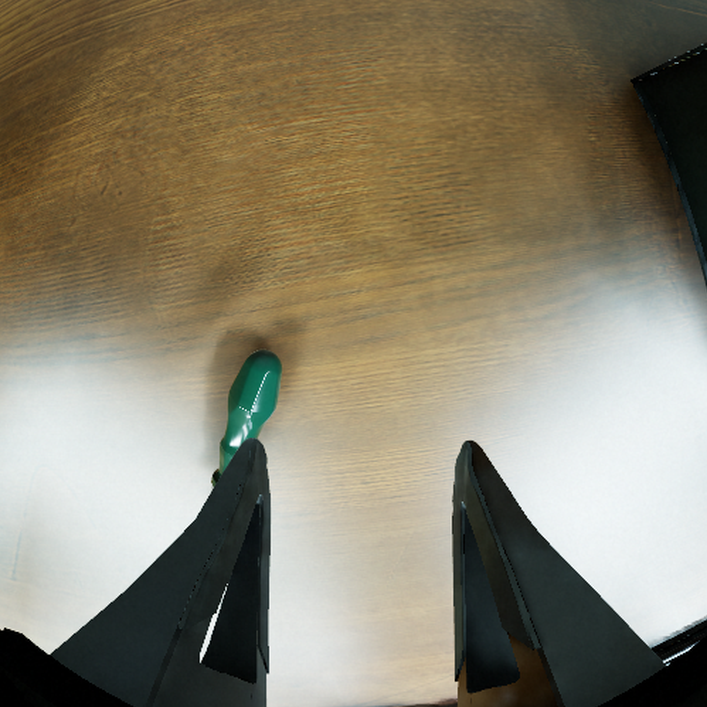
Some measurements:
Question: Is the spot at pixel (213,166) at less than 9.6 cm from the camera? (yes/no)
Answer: no

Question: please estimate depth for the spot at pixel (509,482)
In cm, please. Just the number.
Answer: 19.9

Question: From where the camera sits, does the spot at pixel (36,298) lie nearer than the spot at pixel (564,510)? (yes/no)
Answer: yes

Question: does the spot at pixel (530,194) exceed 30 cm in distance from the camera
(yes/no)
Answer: no

